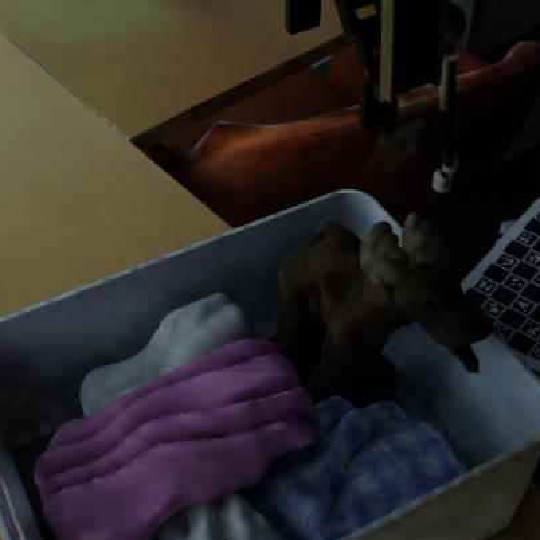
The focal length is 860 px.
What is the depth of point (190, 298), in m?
0.760
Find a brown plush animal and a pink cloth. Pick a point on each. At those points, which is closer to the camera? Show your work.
Brown plush animal: pixel (363, 320), depth ≈ 67.9 cm
Pink cloth: pixel (120, 478), depth ≈ 60.8 cm
Comparison: 60.8 < 67.9
Answer: pink cloth
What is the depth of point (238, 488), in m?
0.611
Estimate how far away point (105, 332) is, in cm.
73.5
